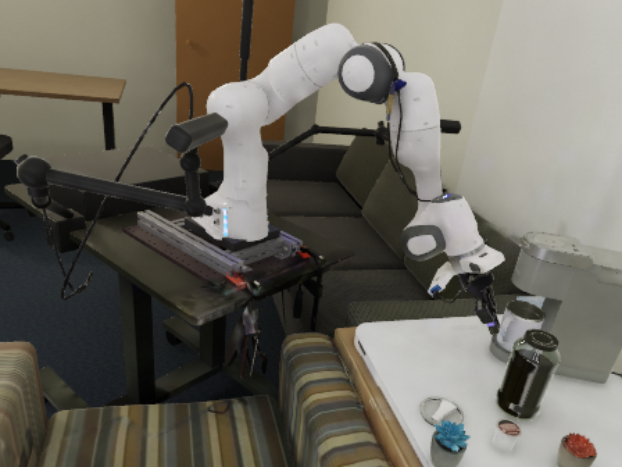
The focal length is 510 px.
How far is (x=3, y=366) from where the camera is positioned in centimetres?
105.1

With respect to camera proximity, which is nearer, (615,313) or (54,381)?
(615,313)

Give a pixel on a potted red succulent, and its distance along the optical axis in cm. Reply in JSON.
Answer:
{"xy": [576, 457], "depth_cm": 83.6}

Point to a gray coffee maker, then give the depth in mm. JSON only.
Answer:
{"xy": [546, 267], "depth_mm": 1052}

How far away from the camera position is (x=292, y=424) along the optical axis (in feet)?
3.910

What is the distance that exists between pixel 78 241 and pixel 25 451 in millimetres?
574

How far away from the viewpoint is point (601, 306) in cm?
105.6

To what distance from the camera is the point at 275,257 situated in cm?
141.7

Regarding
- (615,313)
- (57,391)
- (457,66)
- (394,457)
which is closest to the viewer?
(394,457)

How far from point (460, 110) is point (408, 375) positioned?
1587 millimetres

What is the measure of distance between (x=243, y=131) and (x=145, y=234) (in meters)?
0.465

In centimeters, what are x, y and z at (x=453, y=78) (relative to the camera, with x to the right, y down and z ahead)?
(66.7, -71.3, 239.5)

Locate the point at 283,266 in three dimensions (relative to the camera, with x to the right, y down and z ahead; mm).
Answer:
(-71, 91, 1375)

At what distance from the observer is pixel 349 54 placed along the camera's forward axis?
3.407 feet

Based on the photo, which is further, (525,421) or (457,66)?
(457,66)

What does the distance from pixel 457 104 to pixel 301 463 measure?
5.923 ft

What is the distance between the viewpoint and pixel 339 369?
3.855 ft

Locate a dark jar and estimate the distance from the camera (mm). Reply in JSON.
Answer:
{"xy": [524, 395], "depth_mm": 960}

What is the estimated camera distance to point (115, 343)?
2.176m

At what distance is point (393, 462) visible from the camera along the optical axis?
0.946 metres
